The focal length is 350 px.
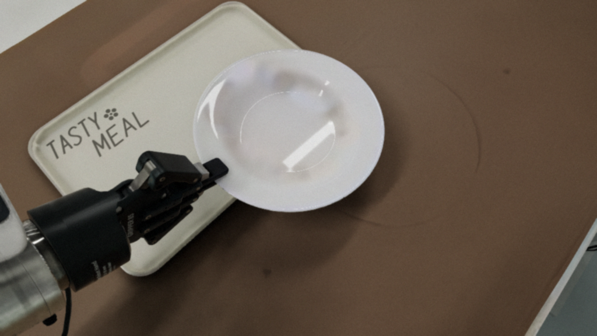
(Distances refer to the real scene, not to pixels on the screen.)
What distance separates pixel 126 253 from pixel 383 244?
0.940 ft

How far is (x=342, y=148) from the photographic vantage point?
0.426 meters

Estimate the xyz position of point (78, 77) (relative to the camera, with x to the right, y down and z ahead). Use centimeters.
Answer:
(-33.5, -13.7, 53.7)

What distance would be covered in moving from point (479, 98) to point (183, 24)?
18.71 inches

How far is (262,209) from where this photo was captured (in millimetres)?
454

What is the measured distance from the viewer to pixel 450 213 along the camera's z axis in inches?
17.70

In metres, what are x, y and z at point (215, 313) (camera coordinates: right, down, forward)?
(-0.095, 0.167, 0.405)

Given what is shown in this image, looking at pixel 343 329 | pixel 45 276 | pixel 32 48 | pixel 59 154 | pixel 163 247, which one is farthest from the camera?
pixel 32 48

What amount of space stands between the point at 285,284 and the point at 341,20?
1.387 feet

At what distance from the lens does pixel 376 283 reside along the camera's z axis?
417 mm

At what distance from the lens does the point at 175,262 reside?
428mm

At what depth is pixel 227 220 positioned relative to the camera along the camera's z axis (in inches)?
17.65

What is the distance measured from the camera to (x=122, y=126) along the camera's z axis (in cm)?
49.9

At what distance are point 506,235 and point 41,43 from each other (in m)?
0.734

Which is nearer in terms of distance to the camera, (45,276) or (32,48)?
(45,276)

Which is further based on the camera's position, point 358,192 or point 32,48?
point 32,48

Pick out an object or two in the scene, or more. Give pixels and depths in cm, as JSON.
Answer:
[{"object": "white round plate", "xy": [259, 112], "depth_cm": 44.8}]

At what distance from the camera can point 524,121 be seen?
503 mm
